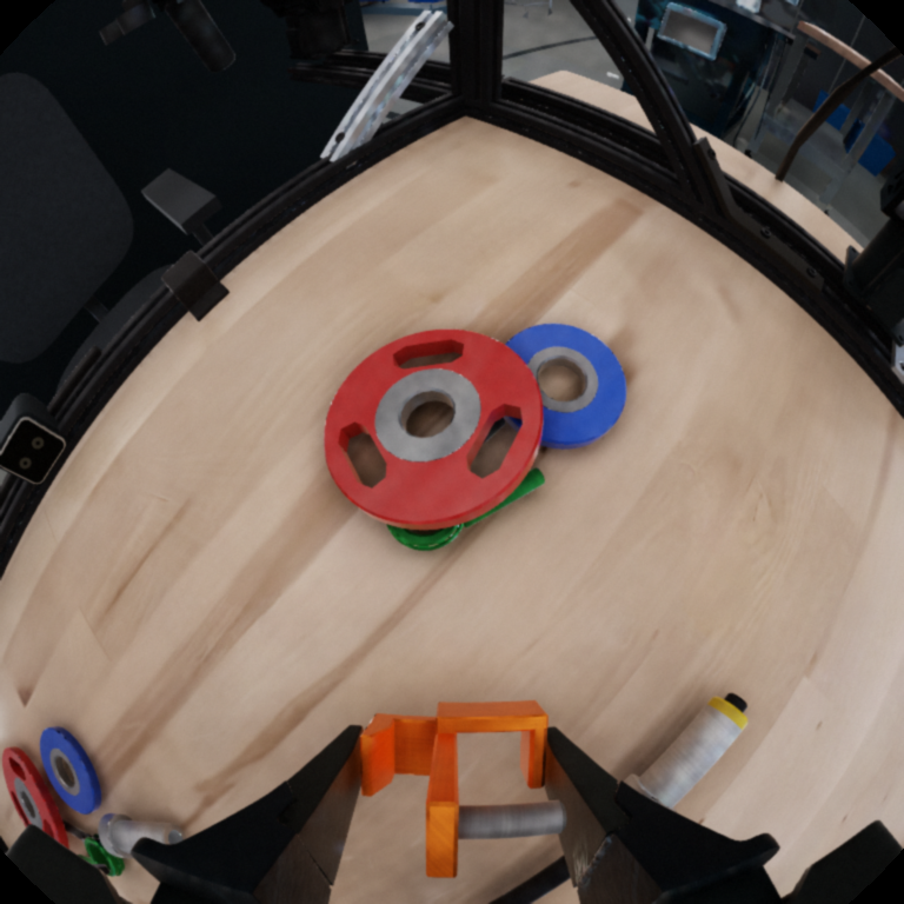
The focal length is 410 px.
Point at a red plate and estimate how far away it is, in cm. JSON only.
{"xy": [484, 394], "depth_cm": 17.0}
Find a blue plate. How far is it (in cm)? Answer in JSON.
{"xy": [604, 401], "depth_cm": 18.0}
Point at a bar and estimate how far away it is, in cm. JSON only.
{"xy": [692, 763], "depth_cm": 11.3}
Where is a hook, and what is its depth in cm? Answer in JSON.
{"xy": [401, 744], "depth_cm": 10.5}
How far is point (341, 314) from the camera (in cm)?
21.4
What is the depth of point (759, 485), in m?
0.17
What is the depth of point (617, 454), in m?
0.18
